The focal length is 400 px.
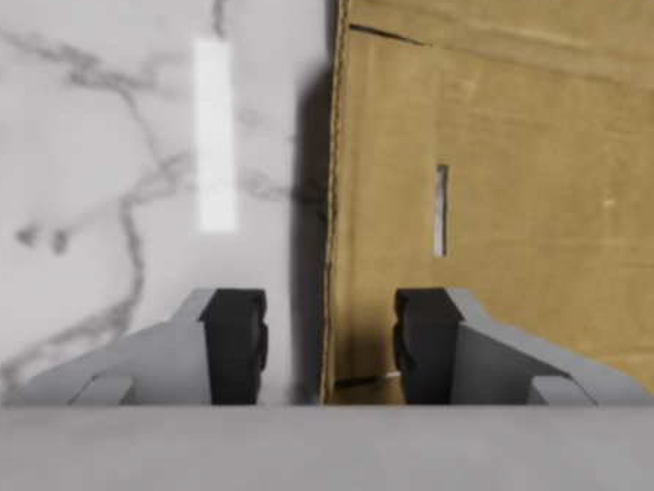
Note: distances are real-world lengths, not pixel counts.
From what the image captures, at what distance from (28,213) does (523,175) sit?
14.4 centimetres

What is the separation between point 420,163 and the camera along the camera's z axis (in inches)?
4.82

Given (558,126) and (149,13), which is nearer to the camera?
(149,13)

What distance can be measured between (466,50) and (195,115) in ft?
0.281

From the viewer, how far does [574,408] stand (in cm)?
3.8

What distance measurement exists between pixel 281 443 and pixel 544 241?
0.441 ft

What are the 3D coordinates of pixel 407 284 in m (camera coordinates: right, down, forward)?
(0.024, 0.012, 0.123)

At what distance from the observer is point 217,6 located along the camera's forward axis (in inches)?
4.28

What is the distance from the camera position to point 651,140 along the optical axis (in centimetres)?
15.6

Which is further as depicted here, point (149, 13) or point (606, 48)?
point (606, 48)

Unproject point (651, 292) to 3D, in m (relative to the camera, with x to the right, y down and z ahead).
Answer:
(0.125, 0.018, 0.155)

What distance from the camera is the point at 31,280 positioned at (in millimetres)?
94

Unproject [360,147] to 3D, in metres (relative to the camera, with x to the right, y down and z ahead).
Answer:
(0.010, -0.028, 0.114)

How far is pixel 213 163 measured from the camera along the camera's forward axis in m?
0.108

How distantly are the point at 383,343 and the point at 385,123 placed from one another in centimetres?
6.5

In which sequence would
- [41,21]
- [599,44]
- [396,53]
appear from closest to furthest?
[41,21] < [396,53] < [599,44]

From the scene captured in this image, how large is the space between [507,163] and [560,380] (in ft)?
0.320

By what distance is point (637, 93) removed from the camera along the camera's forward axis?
0.499 feet

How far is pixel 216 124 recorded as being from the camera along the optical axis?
10.8cm

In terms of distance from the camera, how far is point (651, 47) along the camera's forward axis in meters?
0.145

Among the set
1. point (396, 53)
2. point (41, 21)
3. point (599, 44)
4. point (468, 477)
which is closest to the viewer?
point (468, 477)

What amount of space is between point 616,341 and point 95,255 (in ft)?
0.565

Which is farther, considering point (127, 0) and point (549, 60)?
point (549, 60)
